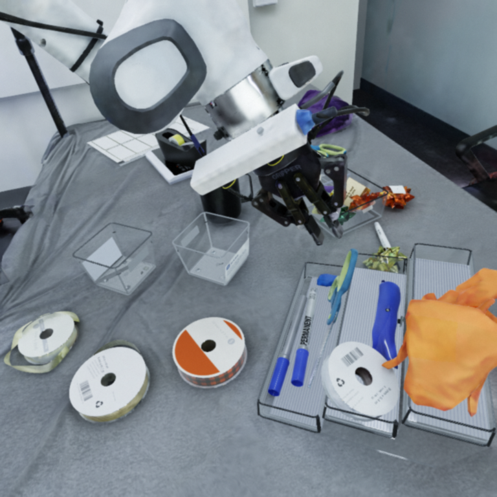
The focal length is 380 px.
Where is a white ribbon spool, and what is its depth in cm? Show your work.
Pixel: (347, 354)
Endpoints: (321, 368), (399, 388)
Size in the image = √((399 − 321)² + (388 − 368)²) = 81 px
True size ≈ 8.5 cm
Depth = focal length × true size ÷ size in the image = 380 × 8.5 ÷ 81 = 39.9 cm
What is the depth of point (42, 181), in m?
1.014
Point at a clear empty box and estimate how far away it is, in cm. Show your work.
Pixel: (217, 252)
Endpoints: (177, 236), (247, 257)
Size in the image = √((247 − 177)² + (257 − 236)²) = 73 px
True size ≈ 12.7 cm
Depth = focal length × true size ÷ size in the image = 380 × 12.7 ÷ 73 = 66.1 cm
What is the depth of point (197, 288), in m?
0.649
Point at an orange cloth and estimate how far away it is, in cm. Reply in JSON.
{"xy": [432, 338], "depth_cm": 37.3}
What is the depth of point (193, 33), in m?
0.362
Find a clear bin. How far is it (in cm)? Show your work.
Pixel: (112, 266)
Endpoints: (93, 280), (151, 232)
Size in the image = √((151 − 93)² + (280 − 232)²) = 75 px
True size ≈ 13.1 cm
Depth = focal length × true size ÷ size in the image = 380 × 13.1 ÷ 75 = 66.4 cm
